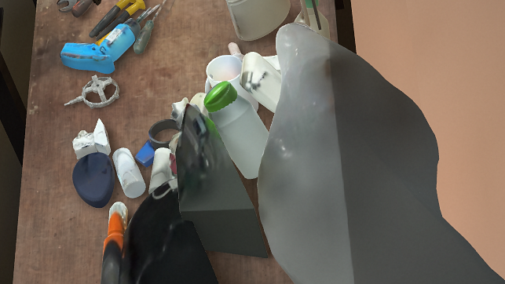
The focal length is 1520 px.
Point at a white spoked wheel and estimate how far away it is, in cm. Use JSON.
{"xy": [98, 83], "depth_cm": 355.9}
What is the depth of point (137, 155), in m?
3.416
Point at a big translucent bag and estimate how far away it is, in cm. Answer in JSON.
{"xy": [384, 207], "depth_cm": 289.7}
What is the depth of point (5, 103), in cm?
390.4
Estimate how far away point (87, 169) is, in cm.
339.9
